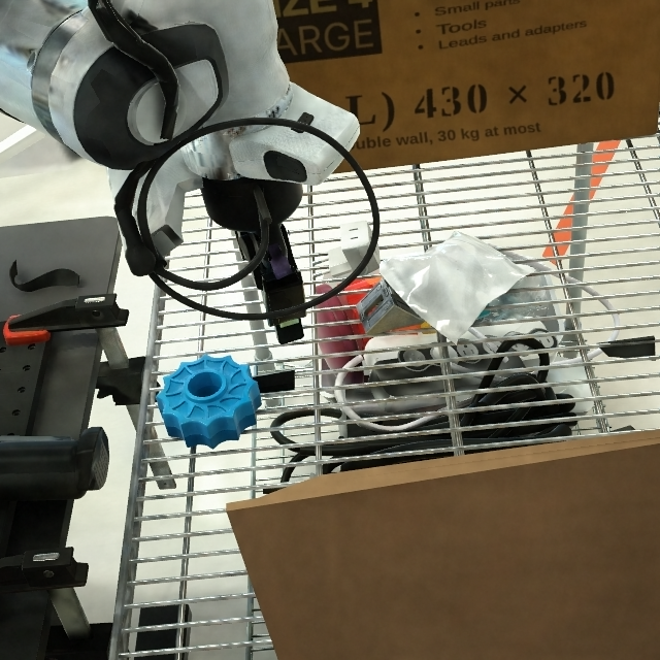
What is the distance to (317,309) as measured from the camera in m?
1.052

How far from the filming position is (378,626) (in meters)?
0.403

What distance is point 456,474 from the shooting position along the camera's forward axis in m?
0.345

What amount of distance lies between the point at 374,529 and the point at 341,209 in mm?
1961

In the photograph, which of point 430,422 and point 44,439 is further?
point 430,422

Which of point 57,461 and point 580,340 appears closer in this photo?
point 57,461

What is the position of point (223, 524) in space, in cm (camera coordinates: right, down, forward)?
(-16.4, 29.8, 176.2)

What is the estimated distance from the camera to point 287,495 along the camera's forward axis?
34.6cm

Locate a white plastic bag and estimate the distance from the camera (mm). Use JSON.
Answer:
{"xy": [428, 284], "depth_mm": 998}

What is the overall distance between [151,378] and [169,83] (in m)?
0.388

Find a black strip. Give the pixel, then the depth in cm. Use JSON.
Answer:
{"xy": [63, 277], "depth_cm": 105.6}

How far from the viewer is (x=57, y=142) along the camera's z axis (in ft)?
8.504

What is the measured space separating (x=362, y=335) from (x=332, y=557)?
25.66 inches

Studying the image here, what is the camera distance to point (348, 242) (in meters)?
1.062

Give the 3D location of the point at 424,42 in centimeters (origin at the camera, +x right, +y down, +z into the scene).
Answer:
(9.0, -27.5, 109.9)

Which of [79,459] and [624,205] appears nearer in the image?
[79,459]

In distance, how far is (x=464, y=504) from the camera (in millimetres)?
361

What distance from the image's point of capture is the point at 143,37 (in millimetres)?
698

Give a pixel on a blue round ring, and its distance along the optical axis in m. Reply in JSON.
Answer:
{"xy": [204, 387], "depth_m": 0.962}

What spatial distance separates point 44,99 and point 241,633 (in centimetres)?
107.3
